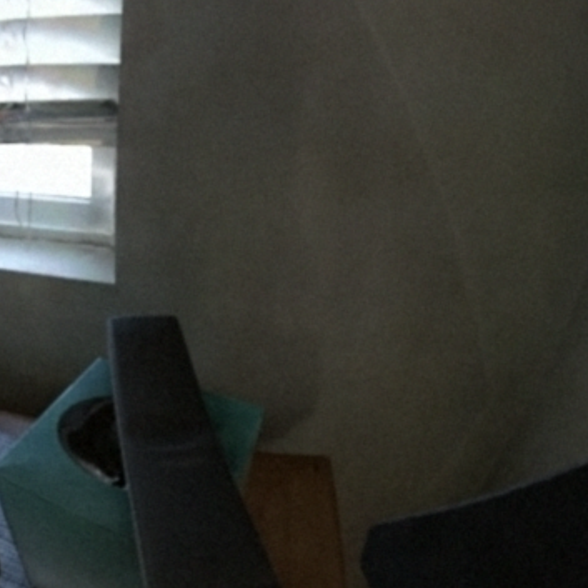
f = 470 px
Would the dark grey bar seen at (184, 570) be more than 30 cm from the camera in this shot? no
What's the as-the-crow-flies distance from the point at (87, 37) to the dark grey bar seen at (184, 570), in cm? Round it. Looks like 39 cm.
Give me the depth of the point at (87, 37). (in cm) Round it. It's 33 cm away.
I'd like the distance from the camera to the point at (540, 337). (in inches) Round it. Roughly 19 in.
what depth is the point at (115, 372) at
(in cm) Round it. The point at (115, 372) sits about 23 cm away.
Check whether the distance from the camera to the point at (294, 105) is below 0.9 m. yes
